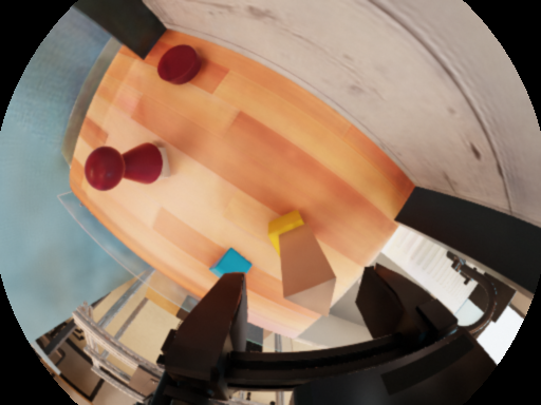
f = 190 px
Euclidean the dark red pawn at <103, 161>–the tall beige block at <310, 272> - 5.3 inches
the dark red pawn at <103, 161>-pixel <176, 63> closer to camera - The dark red pawn at <103, 161>
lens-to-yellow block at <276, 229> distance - 5.9 inches
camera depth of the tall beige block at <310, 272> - 3.4 inches
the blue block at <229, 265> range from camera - 6.9 inches
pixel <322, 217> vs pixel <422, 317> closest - Pixel <422, 317>
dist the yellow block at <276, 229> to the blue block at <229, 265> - 2.5 inches
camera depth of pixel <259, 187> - 6.7 inches
